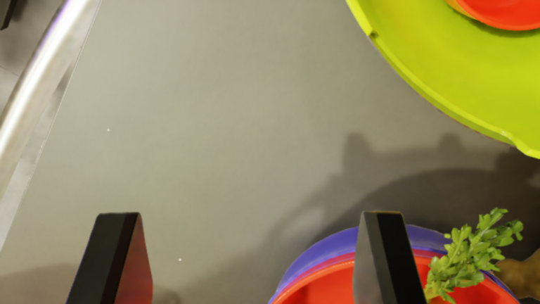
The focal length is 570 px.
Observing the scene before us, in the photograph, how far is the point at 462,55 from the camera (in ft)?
0.730

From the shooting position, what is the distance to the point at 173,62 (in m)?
0.277

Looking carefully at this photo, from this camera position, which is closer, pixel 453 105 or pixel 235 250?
pixel 453 105

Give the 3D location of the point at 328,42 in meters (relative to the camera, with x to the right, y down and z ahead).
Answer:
(0.027, -0.051, 0.265)

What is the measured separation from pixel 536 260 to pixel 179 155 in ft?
0.621

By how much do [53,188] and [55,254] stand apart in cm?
4.5

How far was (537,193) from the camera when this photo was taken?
288 mm

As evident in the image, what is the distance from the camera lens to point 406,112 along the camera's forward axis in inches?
10.88

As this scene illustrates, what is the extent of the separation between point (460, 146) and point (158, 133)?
0.152 metres

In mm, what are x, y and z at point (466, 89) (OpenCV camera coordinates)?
(72, -23, 208)

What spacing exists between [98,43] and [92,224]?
4.17 inches

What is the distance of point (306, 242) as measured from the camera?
1.031 feet

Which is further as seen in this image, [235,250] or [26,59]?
[26,59]

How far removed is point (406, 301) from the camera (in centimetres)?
8.0

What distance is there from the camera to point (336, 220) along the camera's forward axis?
0.306 metres

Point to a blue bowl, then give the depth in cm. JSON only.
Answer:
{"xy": [318, 252], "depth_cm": 28.3}

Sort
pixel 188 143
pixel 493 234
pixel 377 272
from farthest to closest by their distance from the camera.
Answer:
1. pixel 188 143
2. pixel 493 234
3. pixel 377 272

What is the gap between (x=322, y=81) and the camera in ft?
0.898
